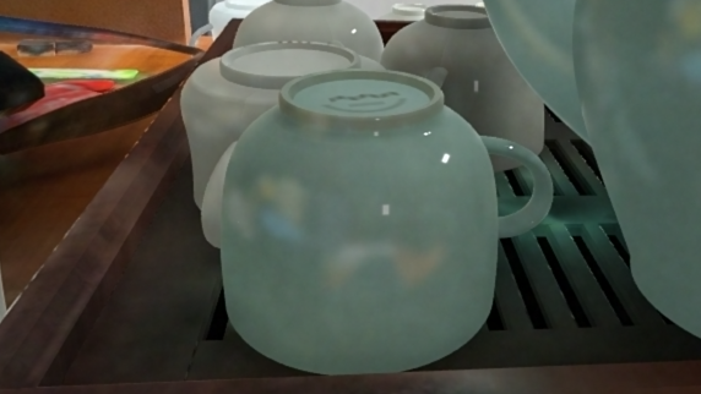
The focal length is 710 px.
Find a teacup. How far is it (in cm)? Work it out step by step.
Position in the image: (329, 179)
Endpoints: (284, 364), (442, 90)
Span in pixels = √((442 − 284)² + (364 − 90)²) = 316 px
True span ≈ 6.4 cm
Distance = focal length × true span / span in pixels = 710 × 6.4 / 316 = 14.4 cm
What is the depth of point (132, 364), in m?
0.142
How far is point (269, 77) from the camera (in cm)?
18.6
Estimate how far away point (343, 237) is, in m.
0.131
